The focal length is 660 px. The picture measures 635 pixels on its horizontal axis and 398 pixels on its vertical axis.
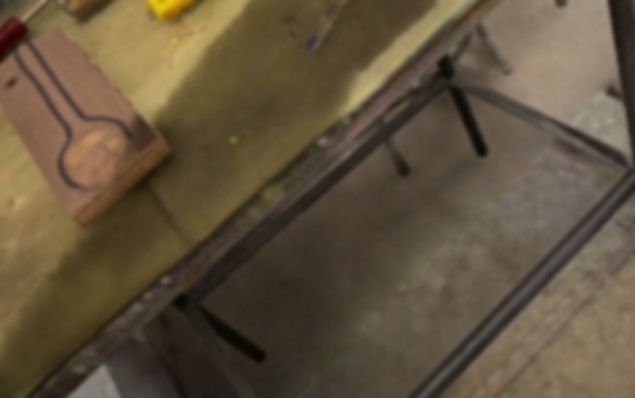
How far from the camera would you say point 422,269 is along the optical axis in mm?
1118

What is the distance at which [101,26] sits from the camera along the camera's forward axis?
0.562m

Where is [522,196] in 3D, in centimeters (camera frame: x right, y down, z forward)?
(35.3, -0.6, 111.3)

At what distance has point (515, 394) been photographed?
953mm

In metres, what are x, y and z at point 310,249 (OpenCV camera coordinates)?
(-0.009, 0.088, 1.233)

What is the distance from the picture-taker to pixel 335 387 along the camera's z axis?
1.074 meters

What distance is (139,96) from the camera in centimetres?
48.7

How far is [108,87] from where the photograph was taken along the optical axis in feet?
1.574

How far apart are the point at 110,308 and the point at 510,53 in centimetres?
109.5

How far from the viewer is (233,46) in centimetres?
47.2

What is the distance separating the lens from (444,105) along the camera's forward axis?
1.289 meters

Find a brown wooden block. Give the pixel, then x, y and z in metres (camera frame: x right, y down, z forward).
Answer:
[60,114], at (-0.182, -0.062, 0.486)
